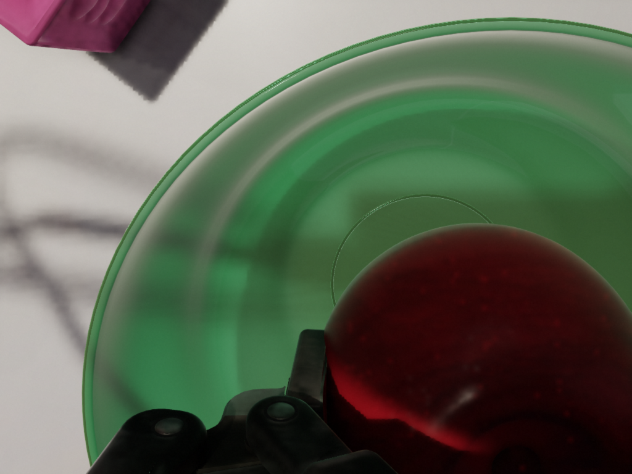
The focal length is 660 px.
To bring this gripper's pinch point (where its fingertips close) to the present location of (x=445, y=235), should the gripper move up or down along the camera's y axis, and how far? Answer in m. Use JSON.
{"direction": "up", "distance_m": 0.033}

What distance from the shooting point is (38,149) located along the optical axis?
0.201 metres

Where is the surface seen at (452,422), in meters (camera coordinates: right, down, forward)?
(0.024, 0.033, 0.116)

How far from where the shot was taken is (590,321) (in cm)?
12.2

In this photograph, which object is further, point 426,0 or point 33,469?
point 33,469

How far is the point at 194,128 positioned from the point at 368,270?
77mm

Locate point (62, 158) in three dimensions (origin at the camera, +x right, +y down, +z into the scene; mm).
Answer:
(-77, -24, 201)

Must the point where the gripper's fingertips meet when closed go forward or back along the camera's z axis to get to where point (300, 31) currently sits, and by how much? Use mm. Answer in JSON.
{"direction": "forward", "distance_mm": 22}

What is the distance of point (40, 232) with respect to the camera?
20.7cm

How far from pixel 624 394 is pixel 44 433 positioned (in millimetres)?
186

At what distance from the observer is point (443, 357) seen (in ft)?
0.392

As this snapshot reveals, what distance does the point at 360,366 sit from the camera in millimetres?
131

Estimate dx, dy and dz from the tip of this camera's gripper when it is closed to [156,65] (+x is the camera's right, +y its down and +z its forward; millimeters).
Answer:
(-85, -83, 26)

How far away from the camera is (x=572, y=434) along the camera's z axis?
0.384 ft

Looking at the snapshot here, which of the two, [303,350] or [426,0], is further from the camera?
[426,0]

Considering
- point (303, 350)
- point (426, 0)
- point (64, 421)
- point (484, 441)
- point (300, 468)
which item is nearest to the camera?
point (300, 468)

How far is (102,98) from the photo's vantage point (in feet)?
0.644

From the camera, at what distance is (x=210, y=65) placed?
19.3cm

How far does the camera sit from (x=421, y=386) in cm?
11.9

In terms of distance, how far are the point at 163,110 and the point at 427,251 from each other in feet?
0.319

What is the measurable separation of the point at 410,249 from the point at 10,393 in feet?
0.501

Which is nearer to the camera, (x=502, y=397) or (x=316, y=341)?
(x=502, y=397)

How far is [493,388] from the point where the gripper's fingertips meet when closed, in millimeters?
53

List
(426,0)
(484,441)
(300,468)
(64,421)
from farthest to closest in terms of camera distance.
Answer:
(64,421) > (426,0) > (484,441) > (300,468)

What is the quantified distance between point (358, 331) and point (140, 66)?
10.9cm

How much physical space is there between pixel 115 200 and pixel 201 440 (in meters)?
0.113

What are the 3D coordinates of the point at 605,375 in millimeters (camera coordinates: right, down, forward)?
(51, 25, 117)
